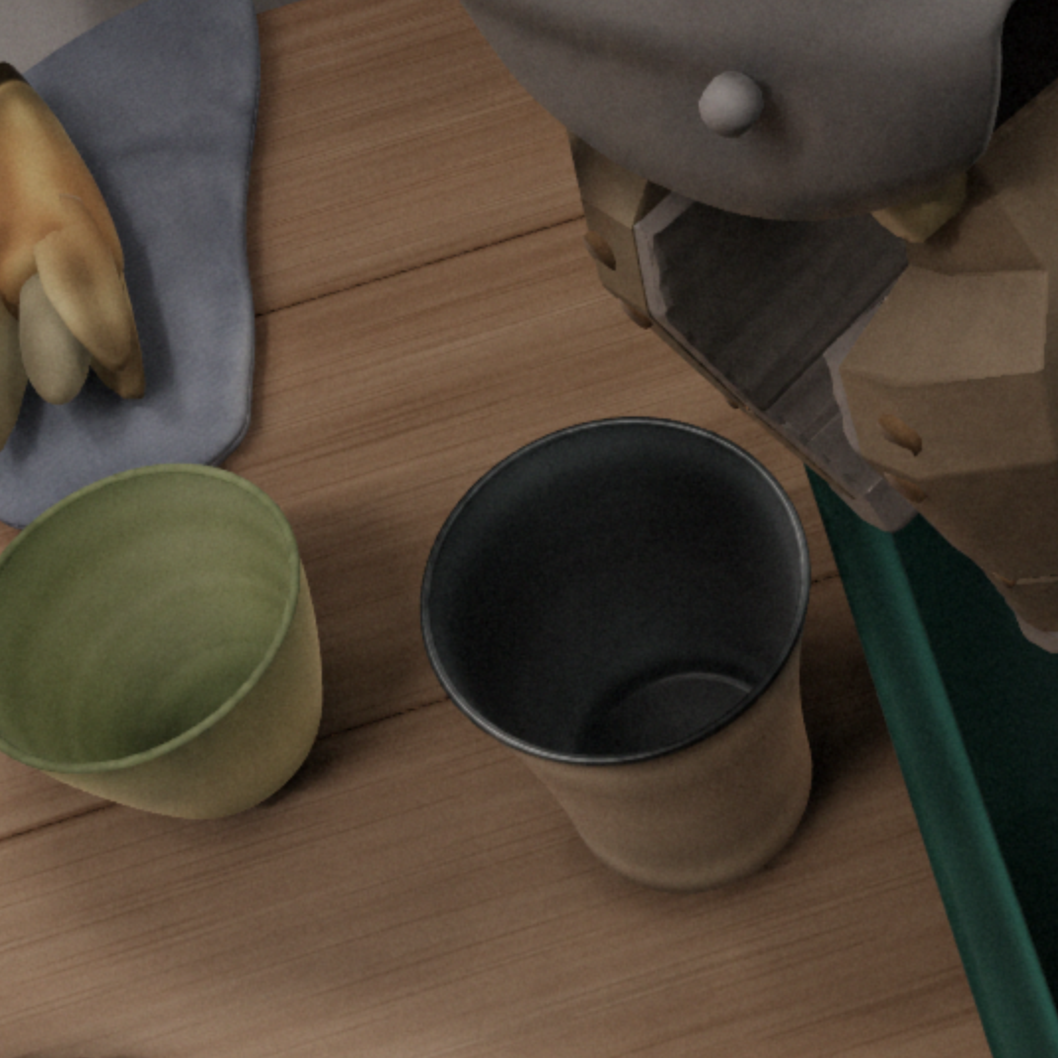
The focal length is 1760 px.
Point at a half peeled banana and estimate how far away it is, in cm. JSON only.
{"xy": [46, 301], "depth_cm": 51.4}
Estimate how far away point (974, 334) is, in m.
0.21
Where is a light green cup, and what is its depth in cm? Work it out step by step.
Location: (204, 595)
Edge pixels: (140, 467), (140, 809)
Span in the image = 809 - 467 = 342 px
Physical span ≈ 8.3 cm
Distance from the camera = focal length · physical span / span in the image = 1760 · 8.3 / 342 = 42.7 cm
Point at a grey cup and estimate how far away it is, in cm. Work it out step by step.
Location: (583, 618)
Edge pixels: (615, 416), (615, 873)
Span in the image = 873 - 416 = 457 px
Physical span ≈ 10.6 cm
Distance from the camera = focal length · physical span / span in the image = 1760 · 10.6 / 457 = 40.8 cm
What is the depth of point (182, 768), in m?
0.39
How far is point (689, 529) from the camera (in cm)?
39.4
